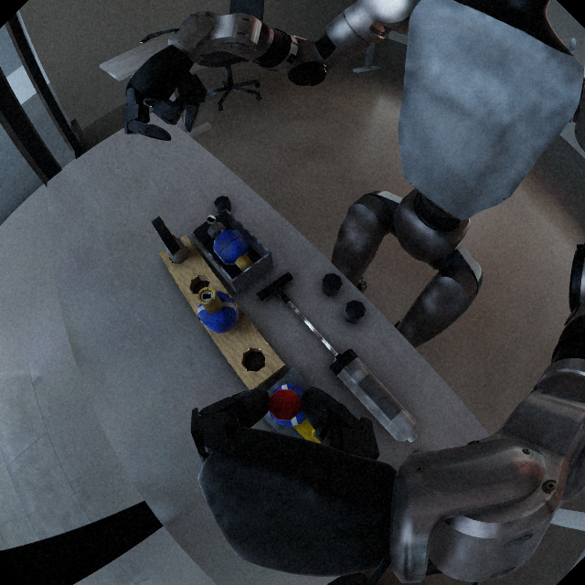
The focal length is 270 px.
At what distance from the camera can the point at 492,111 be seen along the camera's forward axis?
17.6cm

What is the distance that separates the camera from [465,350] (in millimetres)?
1080

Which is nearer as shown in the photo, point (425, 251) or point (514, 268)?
point (425, 251)

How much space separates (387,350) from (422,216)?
0.791 ft

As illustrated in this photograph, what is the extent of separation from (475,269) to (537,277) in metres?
1.474

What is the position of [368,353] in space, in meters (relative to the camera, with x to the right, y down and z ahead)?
(0.106, 0.085, 0.361)

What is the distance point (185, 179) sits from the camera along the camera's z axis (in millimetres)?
519

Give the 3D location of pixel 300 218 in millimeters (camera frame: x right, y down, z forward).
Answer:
(41, -395, 1403)

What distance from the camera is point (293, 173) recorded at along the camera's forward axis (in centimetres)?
156.3

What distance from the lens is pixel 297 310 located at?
14.77 inches

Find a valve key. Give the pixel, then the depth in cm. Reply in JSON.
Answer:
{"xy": [287, 406], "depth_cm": 17.4}

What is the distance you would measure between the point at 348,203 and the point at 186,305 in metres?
1.271

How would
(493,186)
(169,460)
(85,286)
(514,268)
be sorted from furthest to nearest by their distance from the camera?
(514,268) → (85,286) → (169,460) → (493,186)

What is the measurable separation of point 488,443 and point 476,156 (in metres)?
0.303

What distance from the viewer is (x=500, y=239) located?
4.469 ft

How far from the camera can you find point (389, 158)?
1645 millimetres

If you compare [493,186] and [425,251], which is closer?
[493,186]

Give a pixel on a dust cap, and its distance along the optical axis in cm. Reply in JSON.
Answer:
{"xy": [334, 280], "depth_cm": 38.4}

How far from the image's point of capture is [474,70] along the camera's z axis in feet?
0.521
